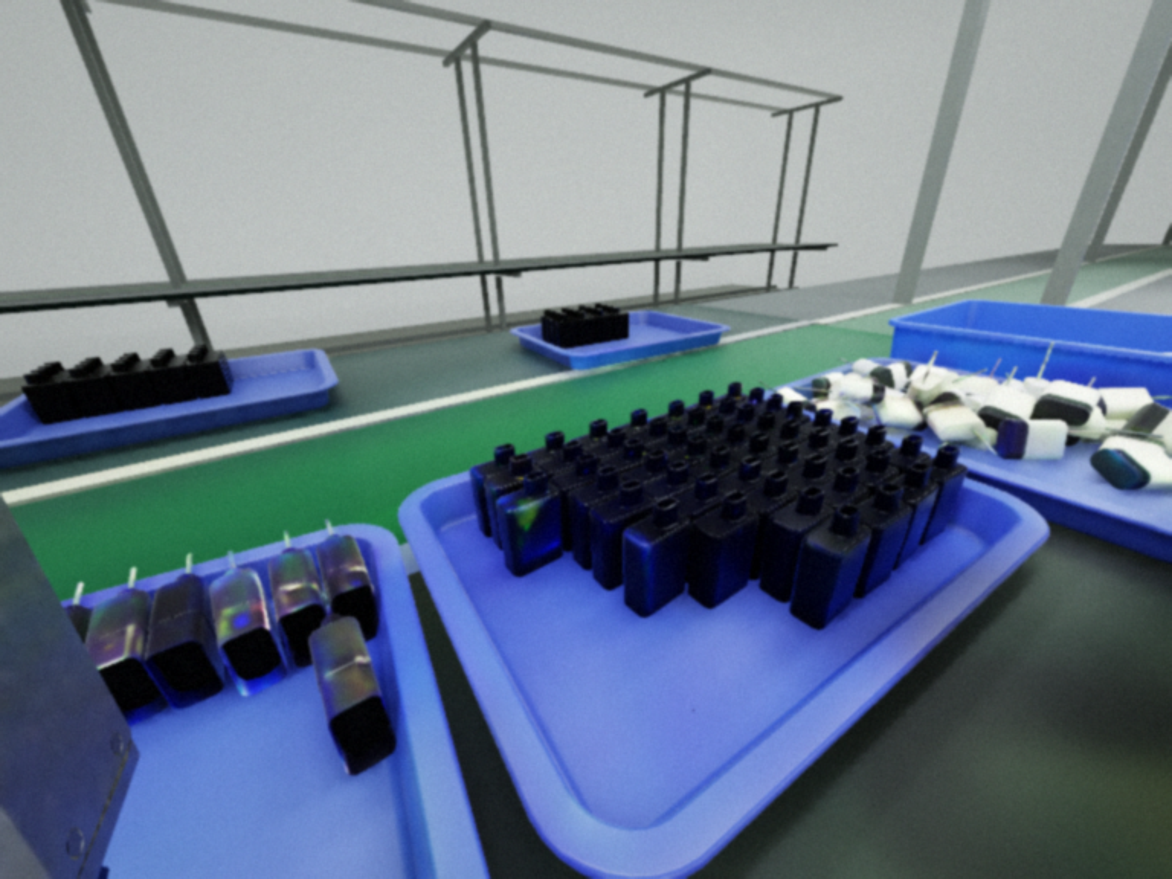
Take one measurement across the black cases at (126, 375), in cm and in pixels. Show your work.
Actual size ≈ 8.4 cm
Opposite edges: (123, 355), (132, 410)
Apparent size = √((132 - 123)² + (410 - 355)²) = 56 px
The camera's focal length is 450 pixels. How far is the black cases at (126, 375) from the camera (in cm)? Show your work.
Distance from the camera = focal length · actual size / apparent size = 450 · 8.4 / 56 = 67.5 cm
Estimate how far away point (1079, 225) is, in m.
1.011
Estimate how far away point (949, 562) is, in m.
0.325
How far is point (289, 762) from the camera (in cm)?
21.5
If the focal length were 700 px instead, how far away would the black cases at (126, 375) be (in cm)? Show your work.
Distance from the camera = focal length · actual size / apparent size = 700 · 8.4 / 56 = 105.0 cm
